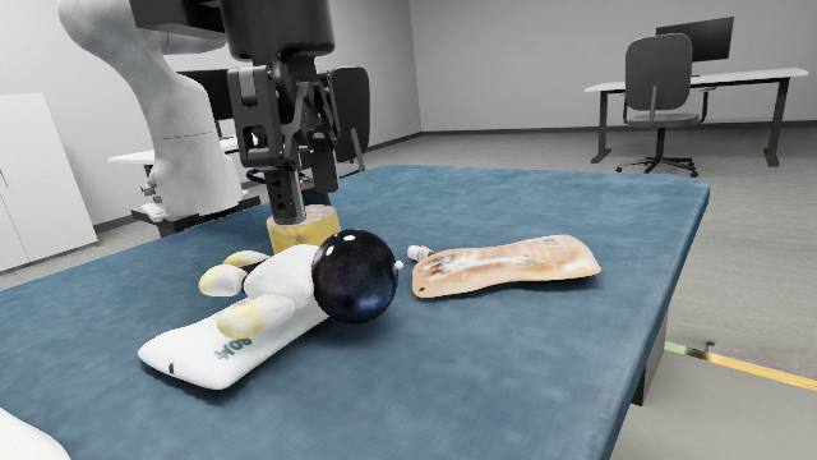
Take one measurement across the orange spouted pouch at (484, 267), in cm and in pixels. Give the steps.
True size ≈ 18.4 cm
Edge pixels: (412, 277), (592, 253)
Size in the image = sqrt((592 - 412)^2 + (277 - 253)^2) = 182 px
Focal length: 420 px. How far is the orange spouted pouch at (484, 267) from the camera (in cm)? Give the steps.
Distance from the camera = focal length * true size / size in the image = 420 * 18.4 / 182 = 42.5 cm
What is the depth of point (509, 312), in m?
0.375
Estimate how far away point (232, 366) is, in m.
0.309
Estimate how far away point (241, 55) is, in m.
0.289
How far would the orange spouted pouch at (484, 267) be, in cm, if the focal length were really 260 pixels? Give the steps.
Distance from the camera = focal length * true size / size in the image = 260 * 18.4 / 182 = 26.3 cm
